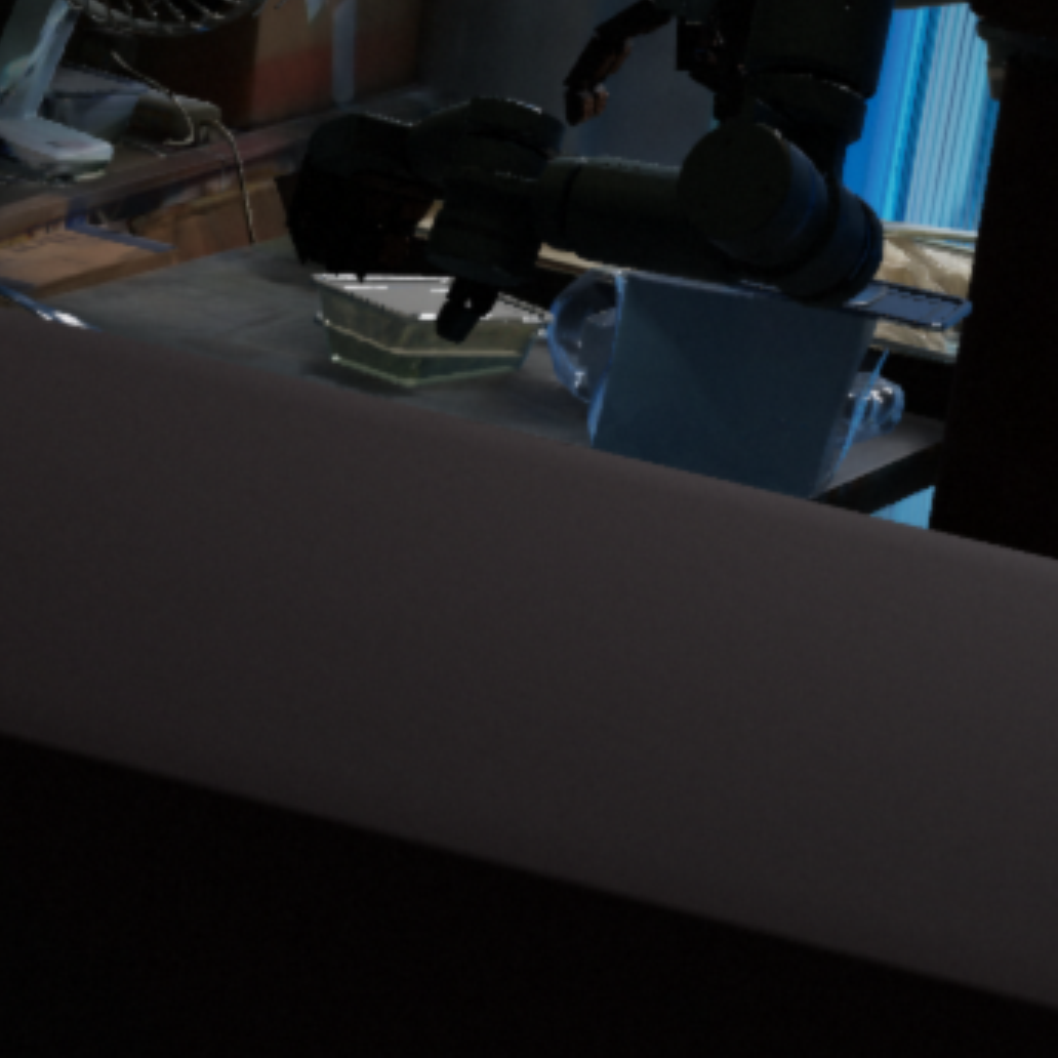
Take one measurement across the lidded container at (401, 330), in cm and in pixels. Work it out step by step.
Actual size ≈ 14.6 cm
Edge pixels: (323, 315), (528, 350)
Size in the image = √((528 − 323)² + (350 − 315)²) = 208 px
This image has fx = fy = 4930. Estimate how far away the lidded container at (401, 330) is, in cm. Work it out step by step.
Depth = focal length × actual size / size in the image = 4930 × 14.6 / 208 = 346.0 cm
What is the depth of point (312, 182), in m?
3.298
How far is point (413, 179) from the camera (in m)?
3.256
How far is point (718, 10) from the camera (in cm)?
365.2
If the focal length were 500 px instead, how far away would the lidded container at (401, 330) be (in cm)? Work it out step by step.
Depth = focal length × actual size / size in the image = 500 × 14.6 / 208 = 35.1 cm
